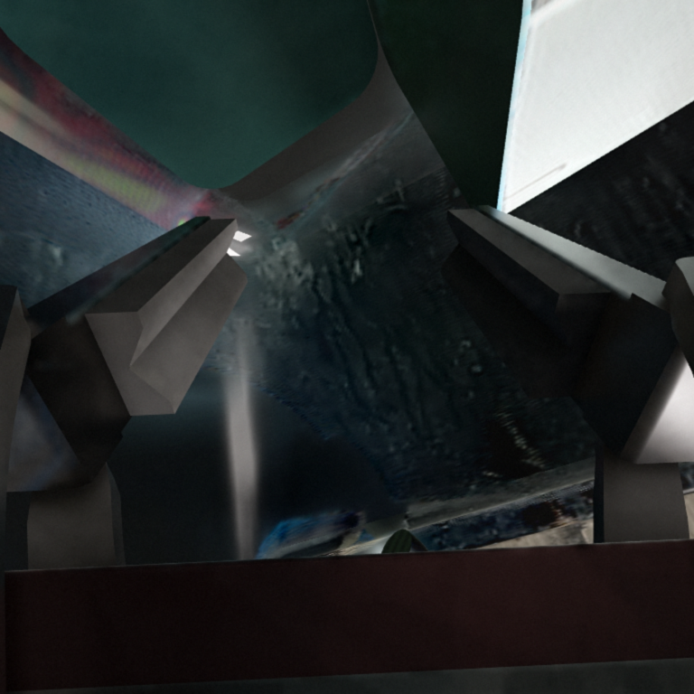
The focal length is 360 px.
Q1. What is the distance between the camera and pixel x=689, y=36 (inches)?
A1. 3.9

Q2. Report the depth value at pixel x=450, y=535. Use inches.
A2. 9.8

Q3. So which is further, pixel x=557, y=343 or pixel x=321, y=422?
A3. pixel x=321, y=422

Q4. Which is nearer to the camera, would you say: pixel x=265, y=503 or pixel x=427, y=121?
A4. pixel x=427, y=121

